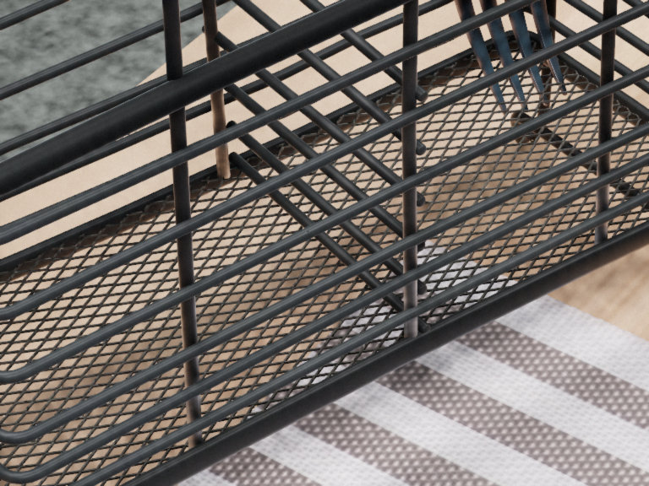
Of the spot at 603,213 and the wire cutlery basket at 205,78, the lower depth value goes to the wire cutlery basket at 205,78.
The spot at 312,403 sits 0.538 metres from the camera.
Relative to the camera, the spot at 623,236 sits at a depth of 0.578 metres.
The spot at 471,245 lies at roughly 0.544 metres from the camera.
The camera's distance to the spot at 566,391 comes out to 0.586 metres.
